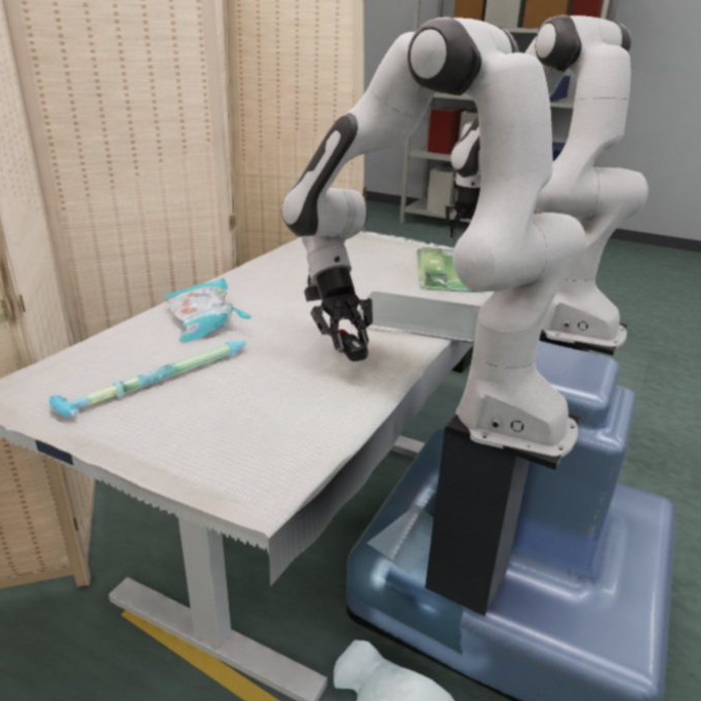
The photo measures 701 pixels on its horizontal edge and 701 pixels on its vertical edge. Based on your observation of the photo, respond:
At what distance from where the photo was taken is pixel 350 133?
110.9cm

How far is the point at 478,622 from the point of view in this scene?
1324 mm

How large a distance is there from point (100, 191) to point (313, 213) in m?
0.84

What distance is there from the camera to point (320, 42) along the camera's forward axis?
6.731ft

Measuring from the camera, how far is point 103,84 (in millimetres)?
1615

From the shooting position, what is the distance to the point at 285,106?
2.17 meters

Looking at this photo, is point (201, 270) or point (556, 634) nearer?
point (556, 634)

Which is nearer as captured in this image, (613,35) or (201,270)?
(613,35)

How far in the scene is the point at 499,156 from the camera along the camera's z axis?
0.96 metres

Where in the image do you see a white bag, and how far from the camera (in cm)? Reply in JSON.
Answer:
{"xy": [396, 691], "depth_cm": 133.8}

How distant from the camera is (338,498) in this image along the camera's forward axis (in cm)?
109.2

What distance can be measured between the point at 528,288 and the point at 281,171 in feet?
4.75

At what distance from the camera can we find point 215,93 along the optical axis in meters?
1.71

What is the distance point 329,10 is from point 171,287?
1.02m

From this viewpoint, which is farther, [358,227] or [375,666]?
[375,666]

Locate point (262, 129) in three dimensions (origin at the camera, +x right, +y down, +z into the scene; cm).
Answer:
(-31.5, -78.7, 222.9)

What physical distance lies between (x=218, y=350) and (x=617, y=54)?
1042 mm

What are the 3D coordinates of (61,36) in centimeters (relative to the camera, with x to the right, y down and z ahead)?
(-71.3, -77.3, 154.0)
